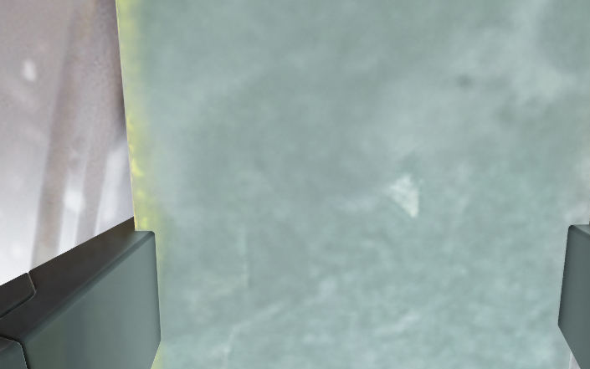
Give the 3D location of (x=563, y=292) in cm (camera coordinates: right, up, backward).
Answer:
(4.6, -1.9, -9.6)

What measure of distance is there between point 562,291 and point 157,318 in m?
0.070

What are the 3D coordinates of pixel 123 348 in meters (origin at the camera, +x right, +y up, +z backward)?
(-0.025, -0.024, -0.084)

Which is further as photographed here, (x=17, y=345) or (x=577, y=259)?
(x=577, y=259)

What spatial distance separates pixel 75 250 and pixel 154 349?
0.023m

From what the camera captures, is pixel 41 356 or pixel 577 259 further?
pixel 577 259

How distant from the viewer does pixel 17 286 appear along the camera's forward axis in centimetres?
7.2

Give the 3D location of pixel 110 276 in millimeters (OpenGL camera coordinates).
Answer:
(-25, -12, -78)

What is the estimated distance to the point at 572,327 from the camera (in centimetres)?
9.4

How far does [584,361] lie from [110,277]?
0.248ft

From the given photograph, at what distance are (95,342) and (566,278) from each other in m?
0.075

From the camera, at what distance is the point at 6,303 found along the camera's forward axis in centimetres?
6.8

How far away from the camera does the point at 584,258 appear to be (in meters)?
0.089

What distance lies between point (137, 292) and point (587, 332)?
7.2cm

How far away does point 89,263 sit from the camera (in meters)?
0.079

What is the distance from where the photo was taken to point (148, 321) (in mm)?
92

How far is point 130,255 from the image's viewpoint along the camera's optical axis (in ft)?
0.275

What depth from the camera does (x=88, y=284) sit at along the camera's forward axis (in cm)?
7.3

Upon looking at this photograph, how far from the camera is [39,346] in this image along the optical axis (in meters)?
0.063
